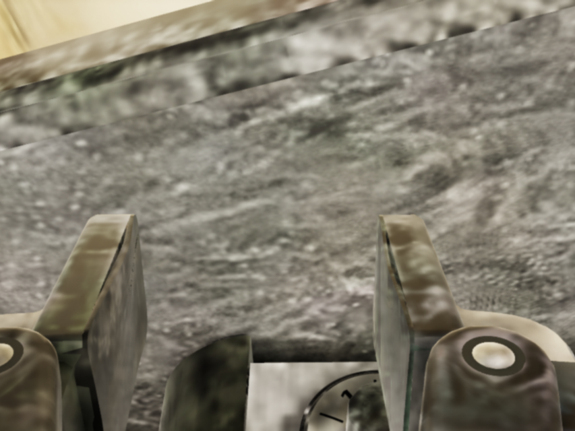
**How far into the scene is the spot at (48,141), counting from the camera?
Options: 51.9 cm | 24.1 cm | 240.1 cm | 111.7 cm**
24.1 cm

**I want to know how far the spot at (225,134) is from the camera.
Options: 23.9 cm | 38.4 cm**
23.9 cm

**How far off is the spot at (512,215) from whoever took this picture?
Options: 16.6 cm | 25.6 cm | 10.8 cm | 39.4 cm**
25.6 cm

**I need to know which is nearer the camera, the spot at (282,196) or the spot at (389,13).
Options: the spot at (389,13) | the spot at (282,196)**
the spot at (389,13)

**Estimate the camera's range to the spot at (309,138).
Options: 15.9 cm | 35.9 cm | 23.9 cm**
23.9 cm

